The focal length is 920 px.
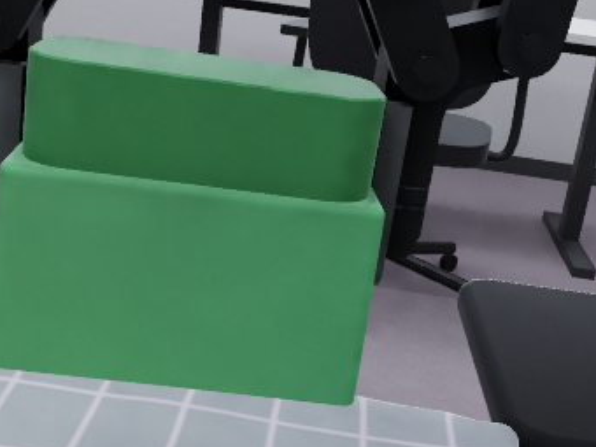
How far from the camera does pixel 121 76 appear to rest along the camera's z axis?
0.471ft

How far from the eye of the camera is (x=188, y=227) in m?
0.150

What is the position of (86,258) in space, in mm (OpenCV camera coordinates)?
(-35, 6, 151)

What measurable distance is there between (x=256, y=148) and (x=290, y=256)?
0.019 metres

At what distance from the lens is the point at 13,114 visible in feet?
0.544

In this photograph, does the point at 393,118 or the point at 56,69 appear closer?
the point at 56,69

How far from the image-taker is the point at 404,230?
18.2 centimetres

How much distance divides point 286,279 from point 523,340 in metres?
1.033

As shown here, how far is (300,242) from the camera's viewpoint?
152 millimetres

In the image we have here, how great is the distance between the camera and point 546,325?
3.930 ft

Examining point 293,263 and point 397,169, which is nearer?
point 293,263

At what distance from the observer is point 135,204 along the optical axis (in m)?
0.149

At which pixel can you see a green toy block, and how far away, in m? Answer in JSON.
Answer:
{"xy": [221, 184], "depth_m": 0.150}

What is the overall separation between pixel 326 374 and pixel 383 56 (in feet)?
0.206

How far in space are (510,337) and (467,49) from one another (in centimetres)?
101.5

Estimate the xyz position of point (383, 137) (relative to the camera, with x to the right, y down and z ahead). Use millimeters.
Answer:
(16, -16, 172)

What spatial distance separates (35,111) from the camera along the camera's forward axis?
0.481 ft
